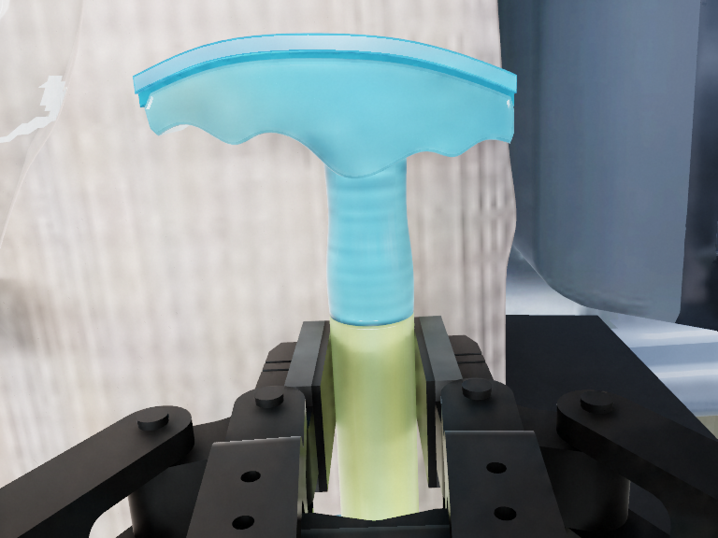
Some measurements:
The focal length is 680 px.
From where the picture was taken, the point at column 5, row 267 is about 20.0 centimeters away.
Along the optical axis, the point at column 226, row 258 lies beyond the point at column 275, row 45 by 7.5 centimeters.
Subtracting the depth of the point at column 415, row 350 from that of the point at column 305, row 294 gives 5.6 centimeters.
